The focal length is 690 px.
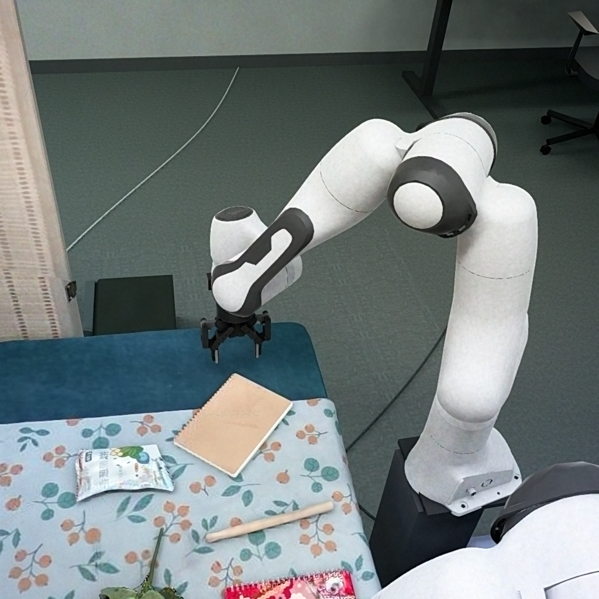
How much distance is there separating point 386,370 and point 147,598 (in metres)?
1.587

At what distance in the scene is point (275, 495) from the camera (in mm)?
1283

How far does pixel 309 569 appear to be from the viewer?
46.55 inches

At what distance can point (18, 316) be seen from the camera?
1524 mm

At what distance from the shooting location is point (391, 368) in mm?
2547

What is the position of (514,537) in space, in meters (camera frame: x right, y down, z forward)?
(0.177, 0.196, 0.571)

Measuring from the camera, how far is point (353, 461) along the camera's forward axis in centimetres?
223.6

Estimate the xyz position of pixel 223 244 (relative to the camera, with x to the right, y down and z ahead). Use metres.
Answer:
(-0.135, -0.098, 1.228)

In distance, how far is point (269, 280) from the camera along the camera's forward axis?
1113 millimetres

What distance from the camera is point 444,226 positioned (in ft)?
2.940

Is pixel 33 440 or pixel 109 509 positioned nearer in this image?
pixel 109 509

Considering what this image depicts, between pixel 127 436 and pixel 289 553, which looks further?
pixel 127 436

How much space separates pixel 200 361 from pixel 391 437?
101.4 centimetres

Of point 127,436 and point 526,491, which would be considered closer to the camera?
point 526,491

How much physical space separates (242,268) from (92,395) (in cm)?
51.5

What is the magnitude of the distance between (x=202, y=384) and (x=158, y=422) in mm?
129

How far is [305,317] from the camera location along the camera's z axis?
8.894 feet

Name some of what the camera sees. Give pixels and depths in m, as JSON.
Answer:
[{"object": "wooden stick", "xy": [316, 510], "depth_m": 1.249}, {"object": "tan notebook", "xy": [210, 434], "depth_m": 1.358}, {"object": "white snack bag", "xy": [138, 463], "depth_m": 1.273}]
